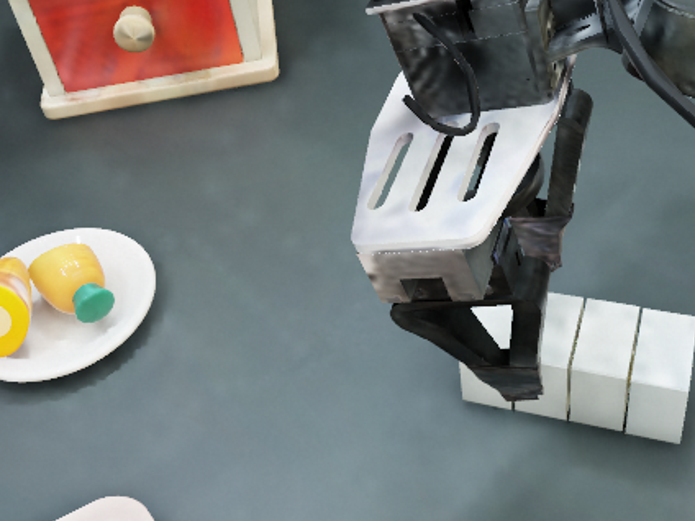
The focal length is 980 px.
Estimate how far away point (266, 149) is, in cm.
57.2
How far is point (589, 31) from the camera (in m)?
0.289
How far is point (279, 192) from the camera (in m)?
0.543
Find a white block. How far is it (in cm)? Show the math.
Location: (599, 371)
Endpoints: (592, 425), (612, 303)
Size in pixels = sqrt((612 - 592)**2 + (425 - 303)**2) = 124 px
Real size ~ 5.1 cm
Distance = focal length * real size / size in pixels = 980 * 5.1 / 124 = 40.3 cm
